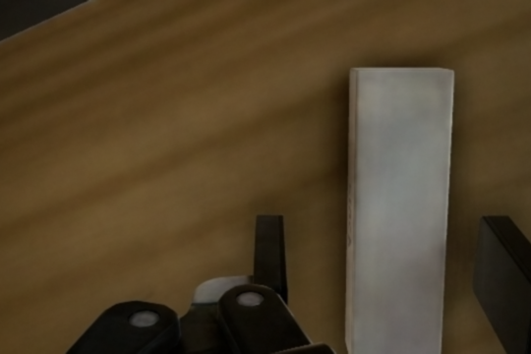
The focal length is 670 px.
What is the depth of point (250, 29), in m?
0.168
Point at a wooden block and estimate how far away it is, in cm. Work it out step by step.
Position in the image: (386, 322)
Edges: (347, 210), (447, 211)
Size in the image = √((447 - 347)² + (211 - 210)²) = 100 px
Actual size ≈ 2.5 cm
Distance from the camera = focal length · actual size / size in the image = 670 · 2.5 / 100 = 16.8 cm
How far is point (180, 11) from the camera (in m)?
0.167
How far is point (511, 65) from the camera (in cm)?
17.2
